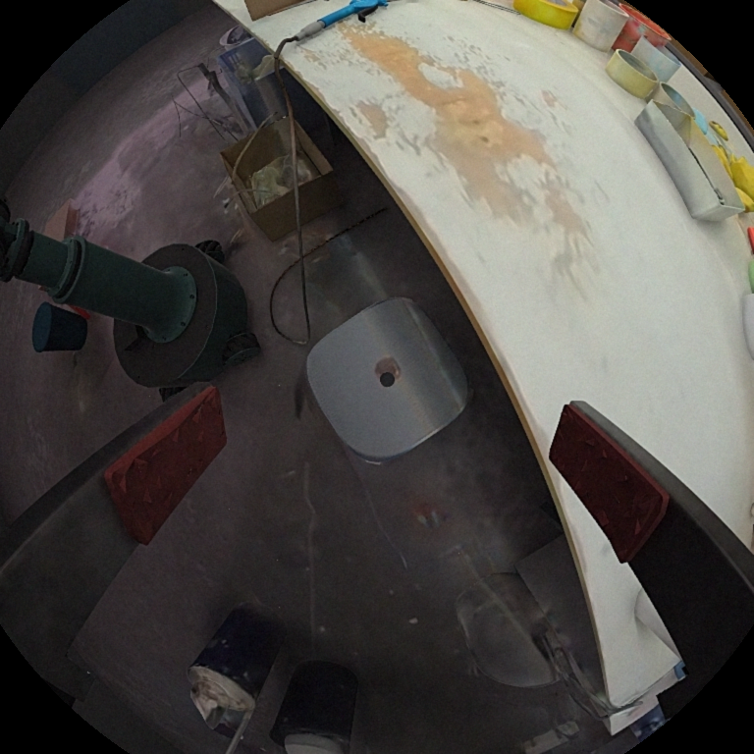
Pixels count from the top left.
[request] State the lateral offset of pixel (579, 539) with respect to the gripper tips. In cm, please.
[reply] right by 20.4
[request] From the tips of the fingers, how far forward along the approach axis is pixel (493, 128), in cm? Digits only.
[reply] 27.6
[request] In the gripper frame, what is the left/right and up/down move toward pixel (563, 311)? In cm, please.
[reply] right by 16.4, up by 1.0
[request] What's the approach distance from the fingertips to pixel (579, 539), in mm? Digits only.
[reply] 117
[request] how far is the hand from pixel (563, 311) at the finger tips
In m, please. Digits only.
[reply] 0.257
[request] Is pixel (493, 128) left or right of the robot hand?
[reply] right
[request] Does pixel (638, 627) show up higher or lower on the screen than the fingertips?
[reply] lower
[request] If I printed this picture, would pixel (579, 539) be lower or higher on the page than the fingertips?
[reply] lower
